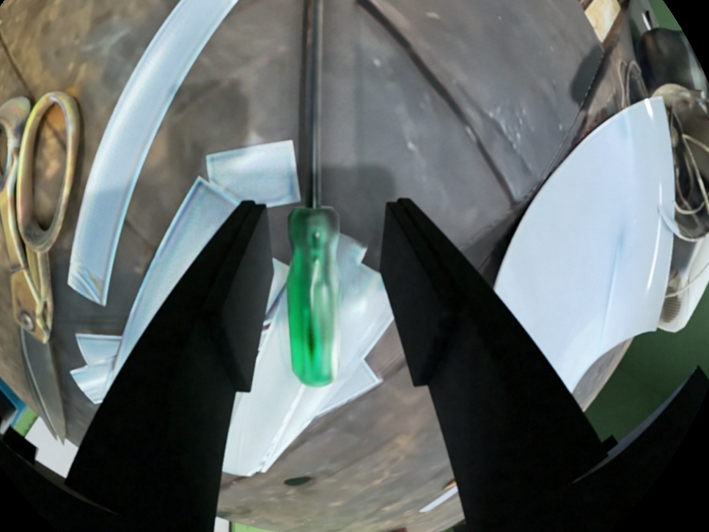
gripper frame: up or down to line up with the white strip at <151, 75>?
For pointing at the white strip at <151, 75>, the required vertical shift in the end effector's frame is up.
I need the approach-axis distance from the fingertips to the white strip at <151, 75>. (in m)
The gripper's remaining advance to be level with the white strip at <151, 75> is 0.033 m.
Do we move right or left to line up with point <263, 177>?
Relative to my fingers, point <263, 177> is on my left.
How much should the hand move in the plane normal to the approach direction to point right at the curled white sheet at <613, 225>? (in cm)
The sideways and vertical offset from the gripper's axis to the curled white sheet at <613, 225> is 24.1 cm to the right and 2.7 cm down.
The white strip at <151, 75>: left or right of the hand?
From the hand's current position, the white strip at <151, 75> is to the left.
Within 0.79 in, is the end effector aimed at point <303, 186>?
Yep.
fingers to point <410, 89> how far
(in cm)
The Euclidean distance from the gripper fingertips to point <410, 89> is 7.6 cm.
